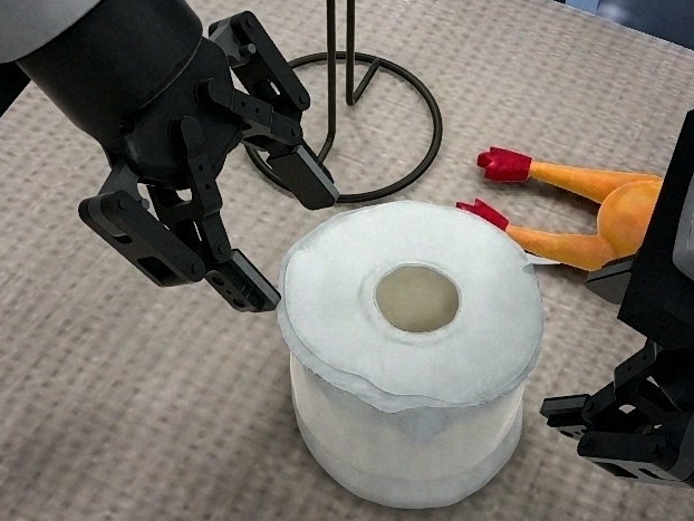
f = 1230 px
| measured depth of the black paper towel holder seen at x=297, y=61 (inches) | 32.2 |
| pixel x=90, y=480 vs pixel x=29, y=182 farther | pixel x=29, y=182 |
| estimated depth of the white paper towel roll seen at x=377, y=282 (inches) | 23.7 |
